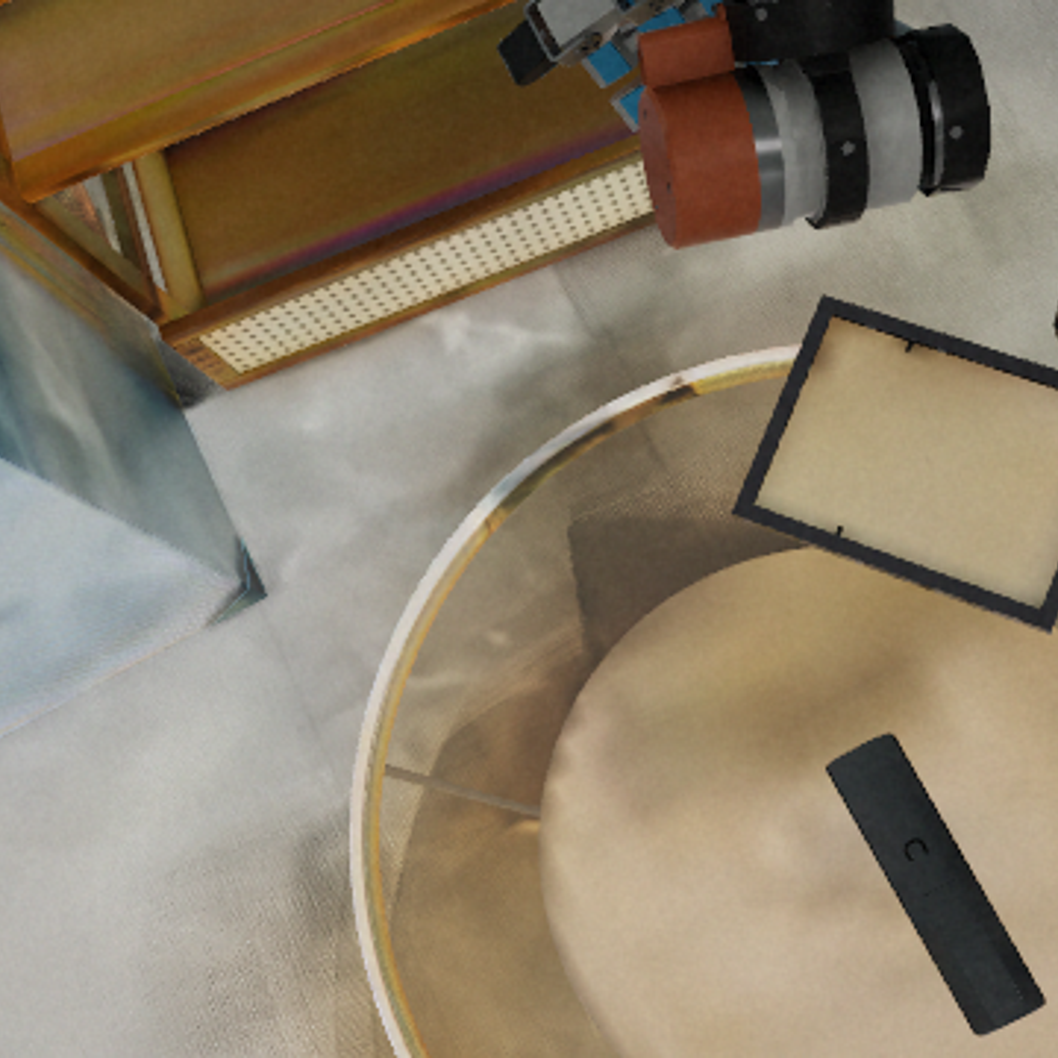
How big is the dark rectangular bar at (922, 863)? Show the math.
Real size ~ 17.8 cm
Edges: (855, 747), (1013, 1022)
Size in the image = sqrt((1013 - 855)**2 + (1022 - 747)**2) = 317 px
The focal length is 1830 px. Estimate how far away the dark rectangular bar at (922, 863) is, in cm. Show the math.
Distance from the camera = focal length * real size / size in the image = 1830 * 17.8 / 317 = 102.8 cm
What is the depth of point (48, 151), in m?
1.352
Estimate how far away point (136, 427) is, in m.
1.597
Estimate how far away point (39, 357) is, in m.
1.432
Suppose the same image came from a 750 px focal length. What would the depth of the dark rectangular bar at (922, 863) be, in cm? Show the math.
Distance from the camera = focal length * real size / size in the image = 750 * 17.8 / 317 = 42.1 cm
